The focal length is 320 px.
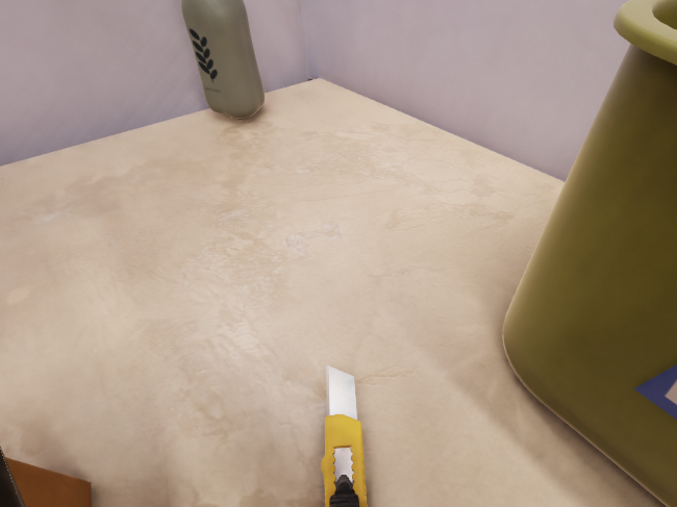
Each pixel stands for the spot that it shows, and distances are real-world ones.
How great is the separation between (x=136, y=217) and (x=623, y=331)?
38.3 centimetres

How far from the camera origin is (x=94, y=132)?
50.3cm

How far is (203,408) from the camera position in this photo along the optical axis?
0.18 meters

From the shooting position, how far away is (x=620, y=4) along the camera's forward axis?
0.928 feet

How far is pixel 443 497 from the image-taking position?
14.3cm

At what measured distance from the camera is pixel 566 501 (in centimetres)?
13.8

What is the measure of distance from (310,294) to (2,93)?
0.46 meters

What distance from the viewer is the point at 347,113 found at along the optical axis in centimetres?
51.0

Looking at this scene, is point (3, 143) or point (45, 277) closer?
point (45, 277)

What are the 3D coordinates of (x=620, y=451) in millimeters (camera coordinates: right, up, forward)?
(139, -99, 136)

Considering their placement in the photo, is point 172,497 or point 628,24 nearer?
point 628,24

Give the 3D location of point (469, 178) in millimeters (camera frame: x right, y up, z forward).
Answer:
(147, 74, 369)

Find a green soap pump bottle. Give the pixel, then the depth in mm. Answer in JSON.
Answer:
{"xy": [226, 35], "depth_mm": 435}

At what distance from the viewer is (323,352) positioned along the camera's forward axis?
211mm

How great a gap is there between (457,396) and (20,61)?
1.924 feet

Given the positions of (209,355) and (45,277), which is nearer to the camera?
(209,355)

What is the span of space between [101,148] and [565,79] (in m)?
0.53

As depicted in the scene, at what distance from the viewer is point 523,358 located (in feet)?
0.56

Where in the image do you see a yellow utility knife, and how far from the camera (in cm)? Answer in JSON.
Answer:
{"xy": [341, 465], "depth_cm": 15.2}
